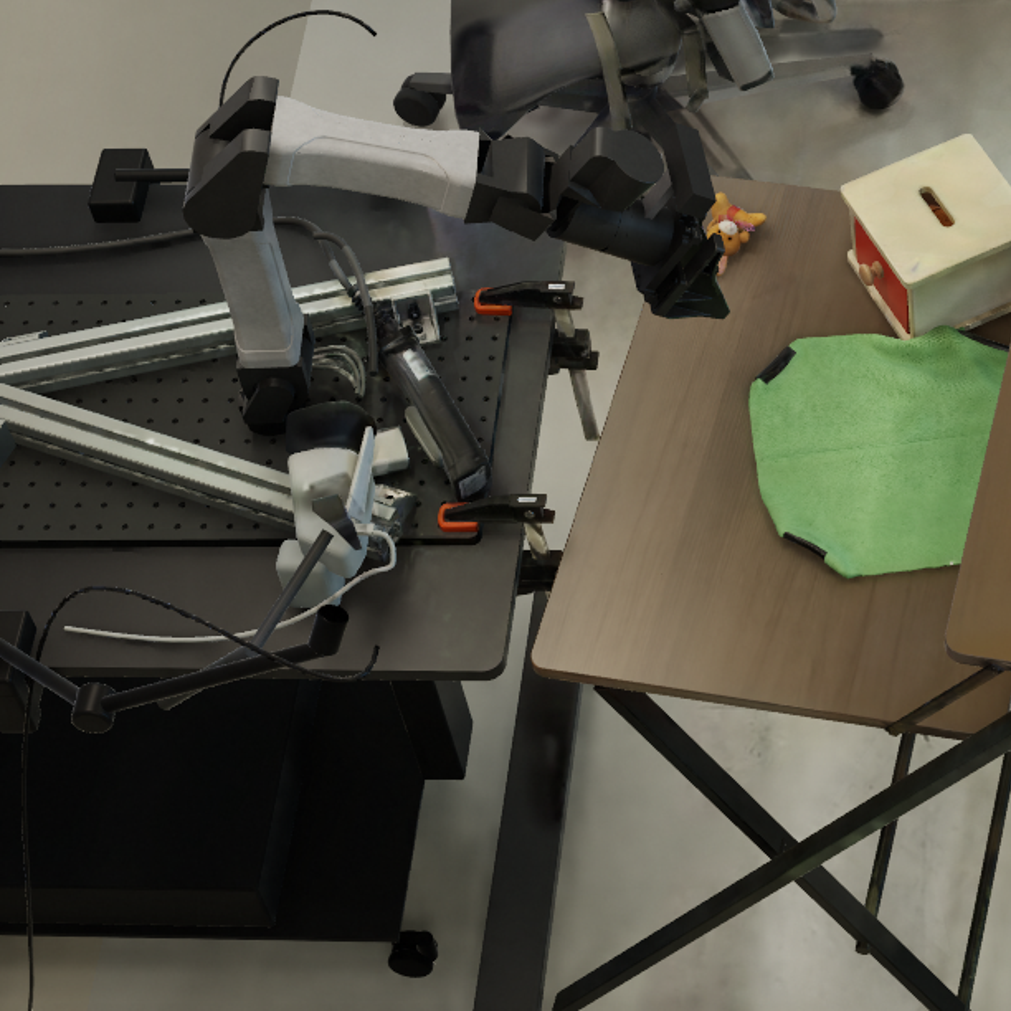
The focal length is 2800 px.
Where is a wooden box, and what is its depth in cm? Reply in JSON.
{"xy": [899, 233], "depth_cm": 276.0}
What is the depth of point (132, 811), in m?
3.118
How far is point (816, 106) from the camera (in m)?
4.027
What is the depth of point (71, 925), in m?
3.135
